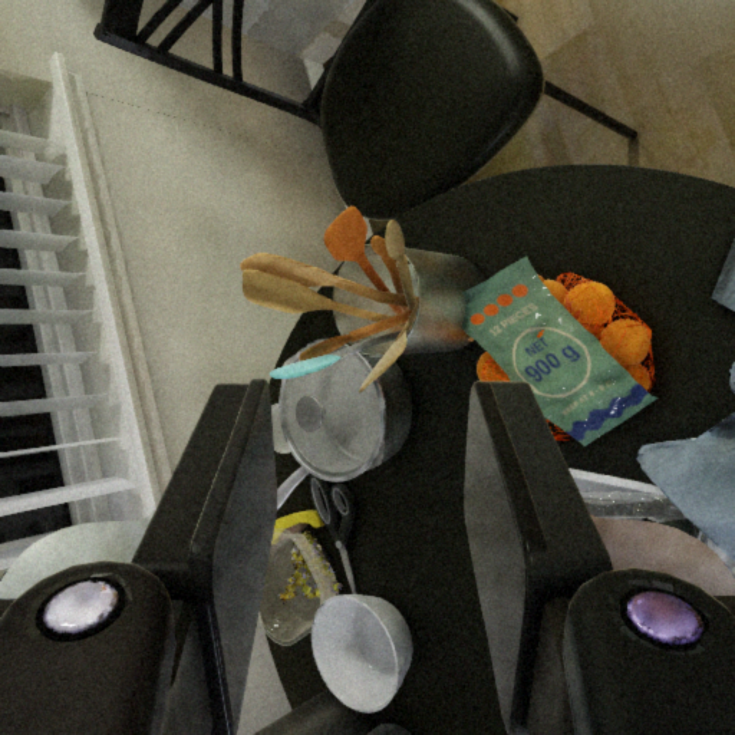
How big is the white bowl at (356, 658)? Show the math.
Actual size ≈ 16.3 cm
Edge pixels: (362, 596), (362, 711)
Apparent size = 711 - 596 = 115 px
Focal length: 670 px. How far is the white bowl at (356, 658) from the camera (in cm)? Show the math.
Distance = focal length * actual size / apparent size = 670 * 16.3 / 115 = 95.0 cm
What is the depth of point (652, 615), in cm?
4.5
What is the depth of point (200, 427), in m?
0.076
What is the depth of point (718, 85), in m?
1.339
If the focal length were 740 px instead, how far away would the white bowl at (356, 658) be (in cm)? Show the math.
Distance = focal length * actual size / apparent size = 740 * 16.3 / 115 = 104.9 cm
